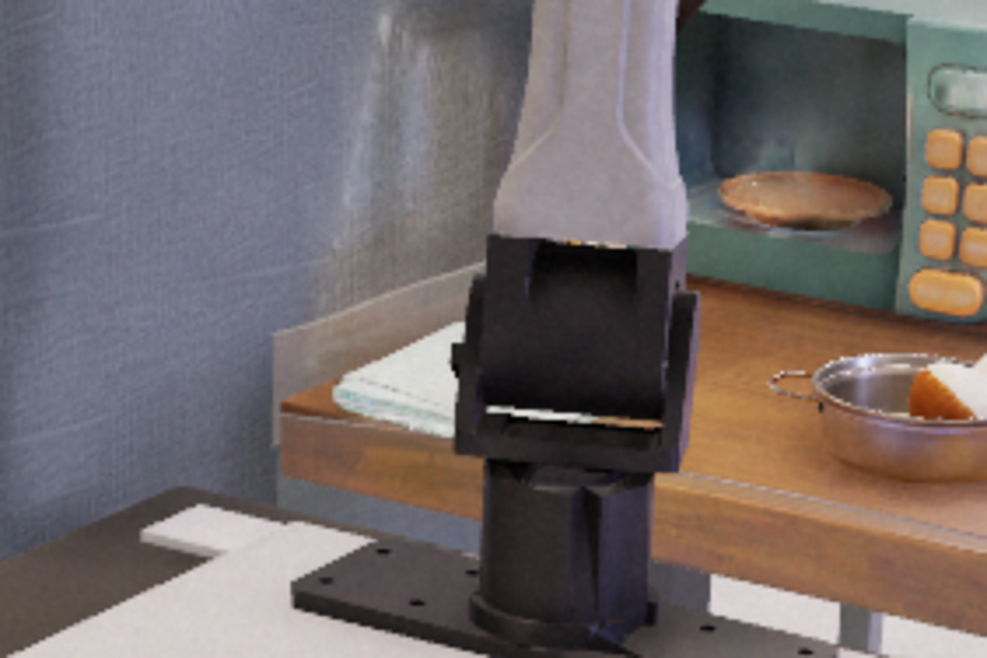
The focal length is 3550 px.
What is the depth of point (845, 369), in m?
1.57
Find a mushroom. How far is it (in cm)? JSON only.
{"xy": [936, 386], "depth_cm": 151.3}
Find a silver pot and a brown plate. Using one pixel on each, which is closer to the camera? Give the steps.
Silver pot: pixel (862, 418), depth ≈ 150.6 cm
Brown plate: pixel (831, 201), depth ≈ 182.9 cm
Depths: 150.6 < 182.9
Closer: silver pot
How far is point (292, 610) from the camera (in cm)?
131.7
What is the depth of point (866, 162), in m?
1.86
